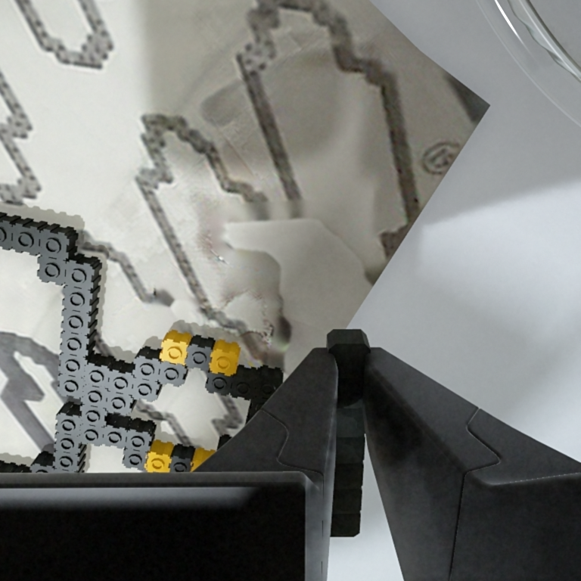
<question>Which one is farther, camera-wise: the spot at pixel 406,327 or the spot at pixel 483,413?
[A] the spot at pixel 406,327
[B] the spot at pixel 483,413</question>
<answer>[A]</answer>
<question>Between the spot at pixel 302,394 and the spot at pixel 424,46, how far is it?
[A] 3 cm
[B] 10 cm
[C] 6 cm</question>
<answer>[B]</answer>
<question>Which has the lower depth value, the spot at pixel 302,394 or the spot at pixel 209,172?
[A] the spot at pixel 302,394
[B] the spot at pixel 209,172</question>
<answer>[A]</answer>
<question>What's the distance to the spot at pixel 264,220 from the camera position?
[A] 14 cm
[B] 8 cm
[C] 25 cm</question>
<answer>[A]</answer>
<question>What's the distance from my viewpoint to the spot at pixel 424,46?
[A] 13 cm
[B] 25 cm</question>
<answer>[A]</answer>
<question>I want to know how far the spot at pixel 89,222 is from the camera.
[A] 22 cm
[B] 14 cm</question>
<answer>[B]</answer>
